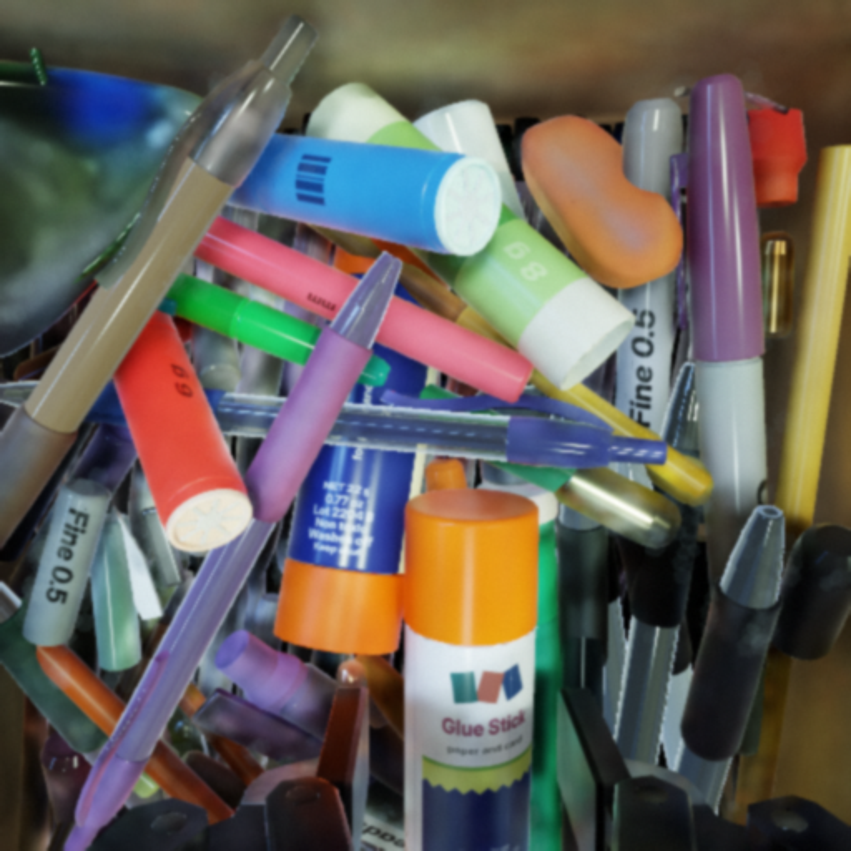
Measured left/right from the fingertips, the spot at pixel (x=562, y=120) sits 2.1 centimeters to the right.
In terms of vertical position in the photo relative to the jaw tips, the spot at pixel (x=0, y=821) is further down.
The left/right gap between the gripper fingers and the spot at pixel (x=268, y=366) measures 4.3 centimeters to the left.
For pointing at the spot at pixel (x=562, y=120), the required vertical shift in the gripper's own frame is up.
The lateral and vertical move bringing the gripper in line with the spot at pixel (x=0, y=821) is 12.1 centimeters to the left and 4.2 centimeters down.
